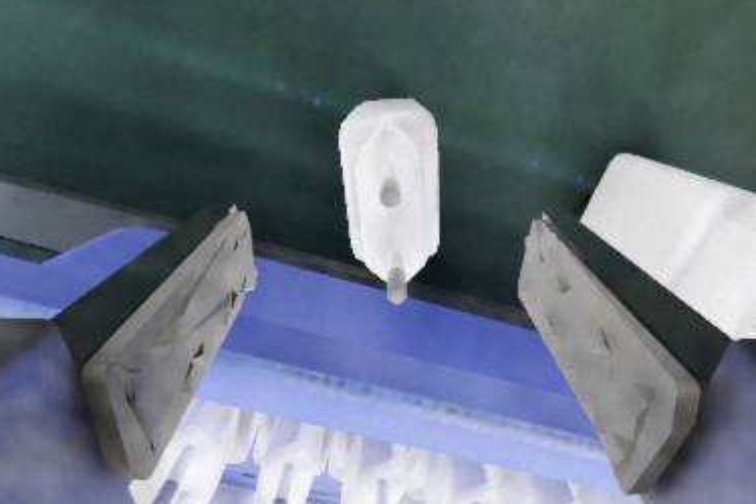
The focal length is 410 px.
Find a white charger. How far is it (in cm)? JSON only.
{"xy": [386, 158], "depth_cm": 8.2}
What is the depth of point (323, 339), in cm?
10.3
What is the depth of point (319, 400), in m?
0.095
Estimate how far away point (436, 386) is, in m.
0.099
